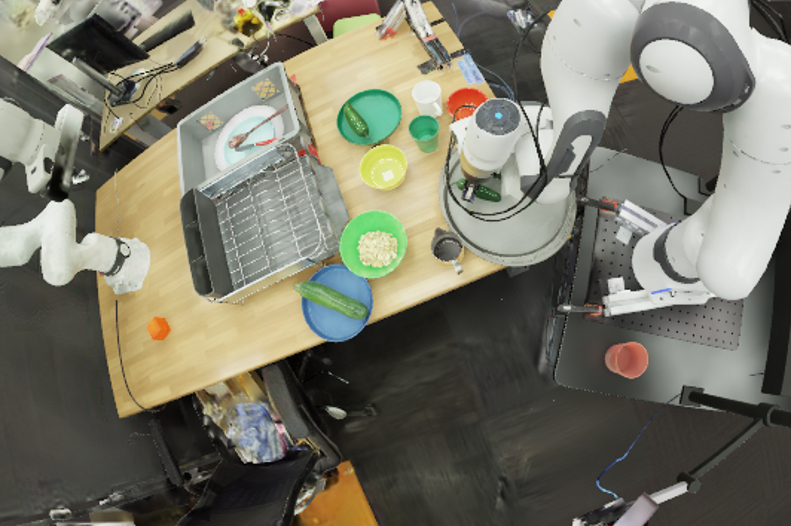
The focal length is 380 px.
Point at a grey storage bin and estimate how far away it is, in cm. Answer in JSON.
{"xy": [195, 134], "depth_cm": 103.3}
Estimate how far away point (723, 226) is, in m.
0.389
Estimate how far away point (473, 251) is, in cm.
88.0
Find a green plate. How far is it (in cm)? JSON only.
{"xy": [387, 104], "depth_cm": 99.2}
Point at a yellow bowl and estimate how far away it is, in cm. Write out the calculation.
Pixel: (373, 170)
Edge pixels: (359, 167), (407, 167)
Size in pixels = 407 - 359 = 48 px
Real size ≈ 12.0 cm
Distance from the camera = focal length * real size / size in pixels = 380 * 12.0 / 48 = 95.0 cm
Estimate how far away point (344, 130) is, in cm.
99.6
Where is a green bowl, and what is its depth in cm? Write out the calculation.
Pixel: (390, 225)
Edge pixels: (373, 209), (373, 277)
Size in pixels = 277 - 209 = 68 px
Real size ≈ 15.8 cm
Distance from the camera = focal length * real size / size in pixels = 380 * 15.8 / 68 = 88.3 cm
